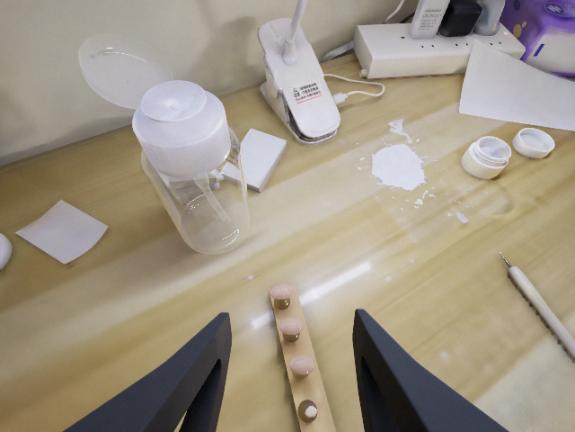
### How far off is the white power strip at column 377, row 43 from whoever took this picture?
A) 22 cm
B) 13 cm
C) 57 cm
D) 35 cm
D)

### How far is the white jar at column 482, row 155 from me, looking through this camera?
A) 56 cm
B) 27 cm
B)

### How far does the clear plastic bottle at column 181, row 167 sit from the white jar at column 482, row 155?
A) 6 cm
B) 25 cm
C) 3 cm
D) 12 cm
B)

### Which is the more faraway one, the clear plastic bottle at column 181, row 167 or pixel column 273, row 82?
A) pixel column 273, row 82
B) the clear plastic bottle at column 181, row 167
A)

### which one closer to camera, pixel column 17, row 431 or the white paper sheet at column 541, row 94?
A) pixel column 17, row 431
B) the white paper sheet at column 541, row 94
A)

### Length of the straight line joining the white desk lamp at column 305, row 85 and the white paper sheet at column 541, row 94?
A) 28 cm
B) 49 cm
A)

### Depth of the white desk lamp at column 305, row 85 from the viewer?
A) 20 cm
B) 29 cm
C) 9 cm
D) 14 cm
B)

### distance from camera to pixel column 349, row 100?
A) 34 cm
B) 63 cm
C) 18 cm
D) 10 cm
A)

